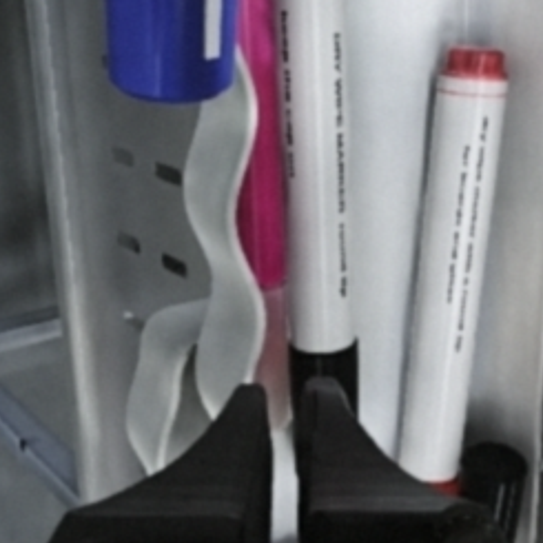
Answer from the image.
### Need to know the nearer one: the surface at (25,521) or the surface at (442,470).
the surface at (442,470)

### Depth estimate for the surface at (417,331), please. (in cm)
25.1 cm

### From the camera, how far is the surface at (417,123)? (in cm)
24.2 cm

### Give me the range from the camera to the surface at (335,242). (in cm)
22.0 cm

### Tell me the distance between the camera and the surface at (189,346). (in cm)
24.3 cm

